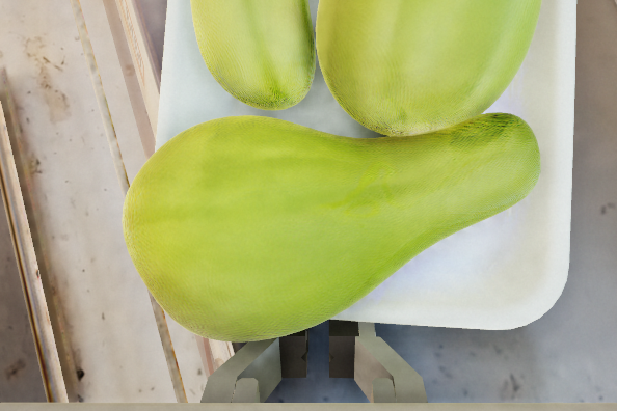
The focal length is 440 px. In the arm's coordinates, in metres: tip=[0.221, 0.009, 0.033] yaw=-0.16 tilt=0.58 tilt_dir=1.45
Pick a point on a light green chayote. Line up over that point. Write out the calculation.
Light green chayote: pixel (244, 20)
Where the gripper would land: (320, 314)
Offset right in the picture: about -0.018 m
Offset up in the picture: about 0.087 m
Picture right, in the arm's axes = (cos(yaw), sin(yaw)) = (cos(-0.16), sin(-0.16)) = (0.987, -0.159)
Picture up, in the arm's axes = (-sin(yaw), cos(yaw)) = (0.159, 0.987)
Move = offset right * picture right + offset up * picture up = -0.018 * (0.987, -0.159) + 0.087 * (0.159, 0.987) = (-0.004, 0.089) m
Target = tip + move = (0.221, 0.009) + (-0.004, 0.089) = (0.217, 0.098) m
Distance to move = sqrt((-0.004)^2 + 0.089^2) = 0.089 m
Lined up before moving (within 0.02 m)? 0.089 >= 0.02, so no
